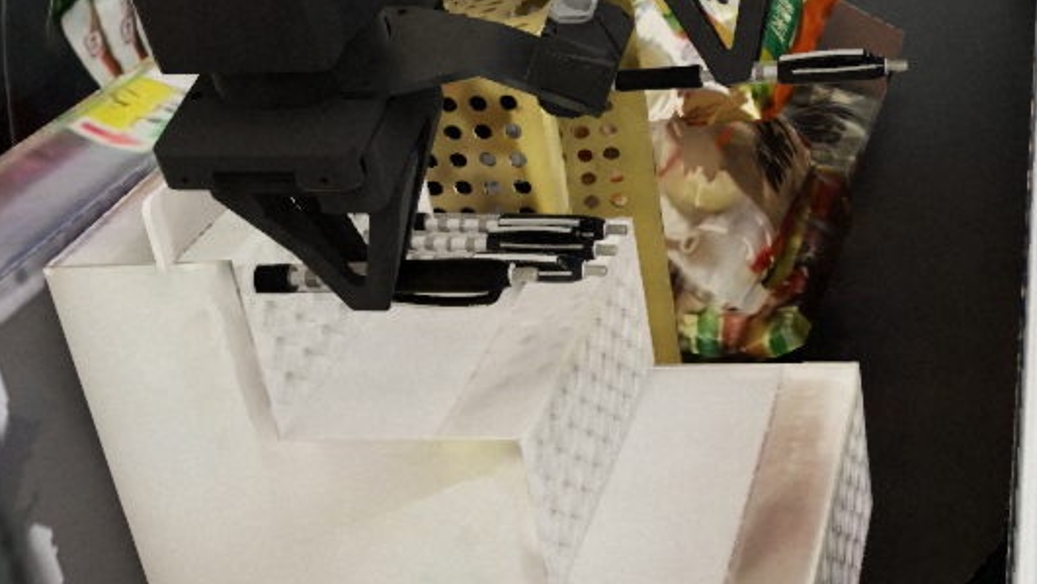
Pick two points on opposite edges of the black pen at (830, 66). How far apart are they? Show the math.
Real size ≈ 6.8 cm
Edge pixels: (752, 71), (908, 62)
Apparent size = √((908 − 752)² + (71 − 62)²) = 156 px
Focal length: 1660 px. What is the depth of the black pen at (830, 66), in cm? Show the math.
Distance from the camera = focal length × real size / apparent size = 1660 × 6.8 / 156 = 72.4 cm
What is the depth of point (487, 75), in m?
0.50
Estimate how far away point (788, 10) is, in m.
1.14
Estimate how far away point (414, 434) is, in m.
0.59
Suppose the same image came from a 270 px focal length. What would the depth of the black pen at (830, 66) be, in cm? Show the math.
Distance from the camera = focal length × real size / apparent size = 270 × 6.8 / 156 = 11.8 cm
